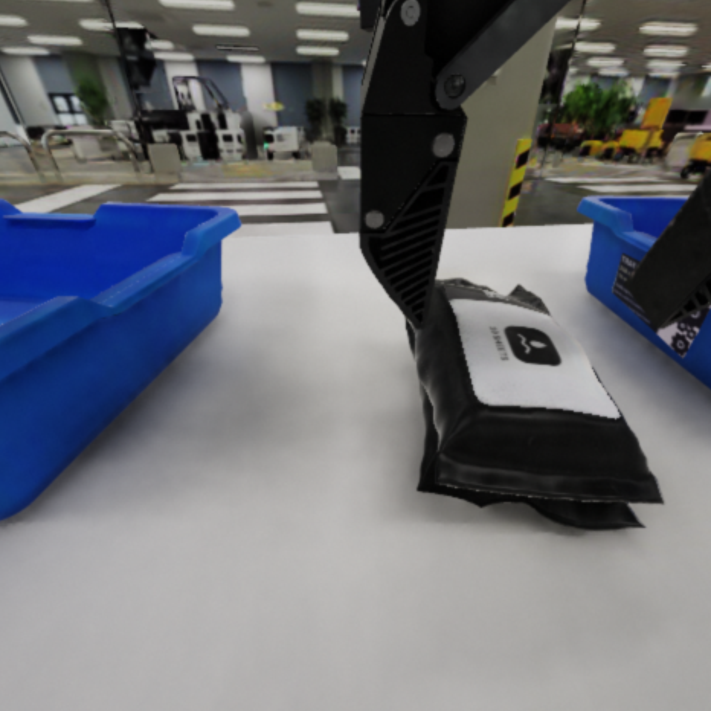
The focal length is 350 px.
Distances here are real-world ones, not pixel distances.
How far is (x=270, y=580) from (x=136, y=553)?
0.05 metres

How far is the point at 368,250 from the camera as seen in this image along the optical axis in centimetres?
10.2

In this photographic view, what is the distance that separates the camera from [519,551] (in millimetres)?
129

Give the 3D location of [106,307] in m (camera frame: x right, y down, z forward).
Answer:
(-0.100, -0.019, 0.141)

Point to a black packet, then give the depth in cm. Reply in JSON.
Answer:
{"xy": [522, 380], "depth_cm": 12.3}

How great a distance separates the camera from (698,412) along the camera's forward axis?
18.6 centimetres

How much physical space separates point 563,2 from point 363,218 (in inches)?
2.19

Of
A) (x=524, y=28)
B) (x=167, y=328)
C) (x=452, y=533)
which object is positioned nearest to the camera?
(x=524, y=28)

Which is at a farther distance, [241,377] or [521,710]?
[241,377]

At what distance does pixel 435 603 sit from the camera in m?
0.12

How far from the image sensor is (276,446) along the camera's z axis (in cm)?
17.2

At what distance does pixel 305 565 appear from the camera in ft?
0.42

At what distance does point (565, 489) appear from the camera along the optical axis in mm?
113

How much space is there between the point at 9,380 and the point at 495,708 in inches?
7.09

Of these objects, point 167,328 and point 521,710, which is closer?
point 521,710

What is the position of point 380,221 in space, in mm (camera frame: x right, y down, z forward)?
(7, -37, 94)

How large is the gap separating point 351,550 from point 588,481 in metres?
0.09

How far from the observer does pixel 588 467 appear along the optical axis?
11.7 cm
